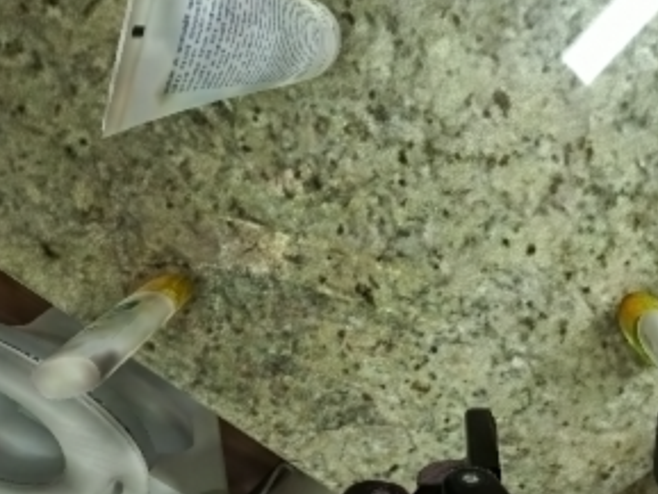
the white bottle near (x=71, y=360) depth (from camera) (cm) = 31
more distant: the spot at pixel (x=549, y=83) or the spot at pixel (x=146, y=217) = spot at pixel (x=146, y=217)
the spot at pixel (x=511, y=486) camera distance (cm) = 42
